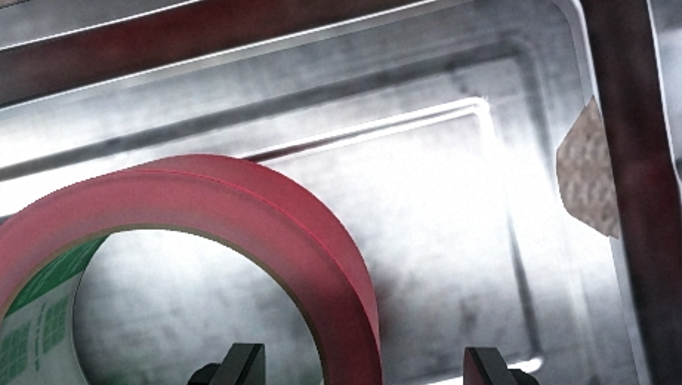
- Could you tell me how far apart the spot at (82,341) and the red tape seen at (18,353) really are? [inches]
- It comes to 1.3 in.
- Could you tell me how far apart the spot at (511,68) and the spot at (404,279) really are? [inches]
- It comes to 2.6 in.
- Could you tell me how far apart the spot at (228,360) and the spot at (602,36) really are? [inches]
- It comes to 5.0 in.
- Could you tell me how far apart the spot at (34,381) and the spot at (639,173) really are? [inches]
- It comes to 6.6 in.
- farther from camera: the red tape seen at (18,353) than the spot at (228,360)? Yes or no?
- yes
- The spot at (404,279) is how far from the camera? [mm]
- Roughly 187 mm from the viewpoint.
